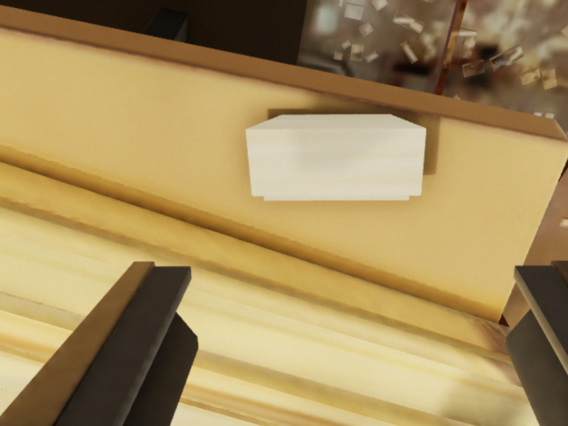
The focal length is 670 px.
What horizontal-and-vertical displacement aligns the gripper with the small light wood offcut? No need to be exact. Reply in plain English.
Pointing the fingers straight at the small light wood offcut calls for a shift of 0 centimeters to the right and 2 centimeters up.
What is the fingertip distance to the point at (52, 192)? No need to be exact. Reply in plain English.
The gap between the jaw tips and the point at (52, 192) is about 10 centimeters.
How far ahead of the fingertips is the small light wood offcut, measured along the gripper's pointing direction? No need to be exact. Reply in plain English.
The axial distance from the jaws to the small light wood offcut is 5 centimeters.
